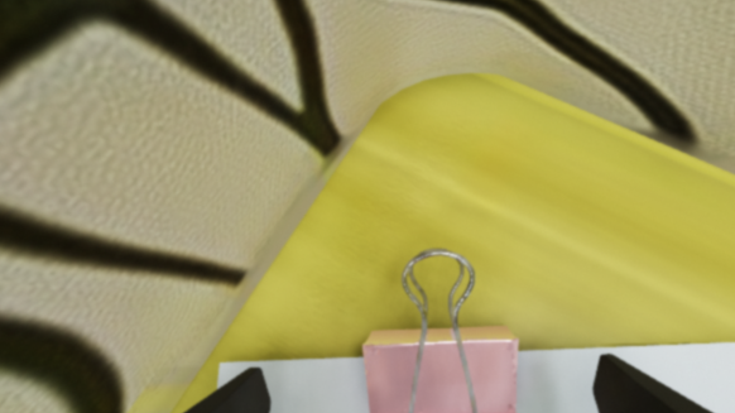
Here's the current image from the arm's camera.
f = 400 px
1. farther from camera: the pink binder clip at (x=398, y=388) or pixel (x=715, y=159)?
pixel (x=715, y=159)
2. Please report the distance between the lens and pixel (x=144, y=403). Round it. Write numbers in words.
fourteen centimetres
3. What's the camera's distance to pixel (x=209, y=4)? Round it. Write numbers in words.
nine centimetres
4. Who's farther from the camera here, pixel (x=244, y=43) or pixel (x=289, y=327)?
pixel (x=289, y=327)
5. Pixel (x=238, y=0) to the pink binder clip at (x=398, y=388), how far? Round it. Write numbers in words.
eleven centimetres
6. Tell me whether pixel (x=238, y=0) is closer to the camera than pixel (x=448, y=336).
yes
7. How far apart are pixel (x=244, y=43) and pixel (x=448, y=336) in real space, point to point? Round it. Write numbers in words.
ten centimetres
